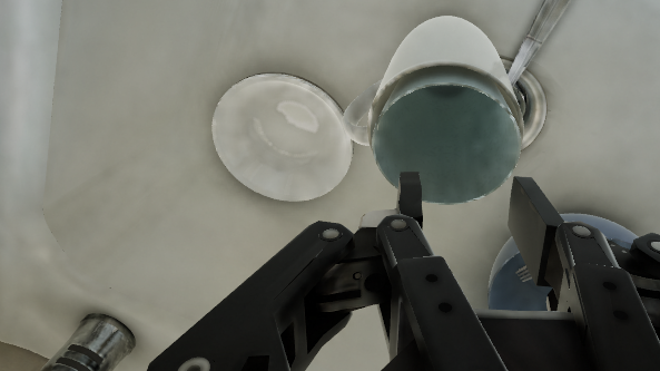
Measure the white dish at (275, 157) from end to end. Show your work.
Real size ≈ 13.6 cm
Edges: (218, 104), (348, 169)
Size in the image = sqrt((348 - 218)^2 + (169 - 104)^2) = 145 px
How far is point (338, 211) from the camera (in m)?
0.486
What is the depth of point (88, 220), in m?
0.346
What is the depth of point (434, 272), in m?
0.095
